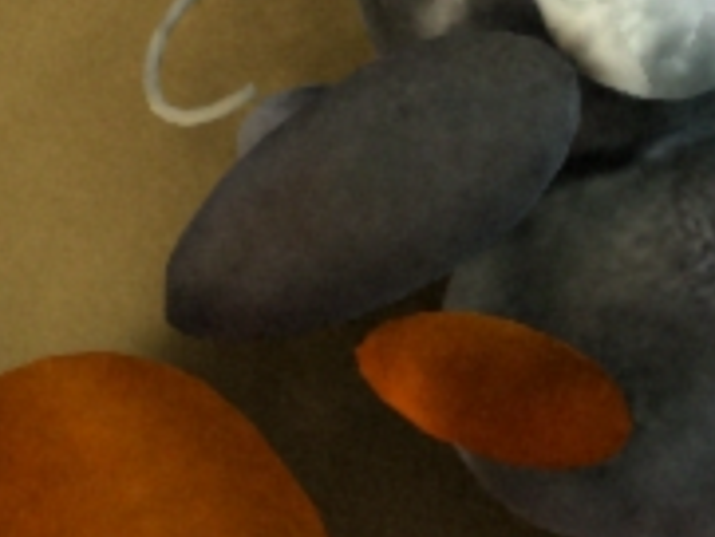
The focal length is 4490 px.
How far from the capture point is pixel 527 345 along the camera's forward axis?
0.300 metres

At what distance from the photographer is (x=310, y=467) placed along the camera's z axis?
352mm

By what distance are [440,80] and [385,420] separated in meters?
0.045

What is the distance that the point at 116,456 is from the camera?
0.293 metres

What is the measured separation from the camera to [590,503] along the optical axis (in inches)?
12.70

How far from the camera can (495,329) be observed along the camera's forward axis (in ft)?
0.991

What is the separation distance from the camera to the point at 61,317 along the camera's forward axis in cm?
35.6

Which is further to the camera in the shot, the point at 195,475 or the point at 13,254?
the point at 13,254

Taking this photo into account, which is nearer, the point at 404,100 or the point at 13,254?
the point at 404,100

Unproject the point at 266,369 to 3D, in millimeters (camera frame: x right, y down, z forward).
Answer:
(-7, 8, 355)

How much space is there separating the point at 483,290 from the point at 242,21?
0.163ft

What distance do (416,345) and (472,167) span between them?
0.017m

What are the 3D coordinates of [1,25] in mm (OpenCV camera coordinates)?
(-29, -20, 365)

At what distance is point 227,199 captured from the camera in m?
0.319

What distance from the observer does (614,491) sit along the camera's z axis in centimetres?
32.2
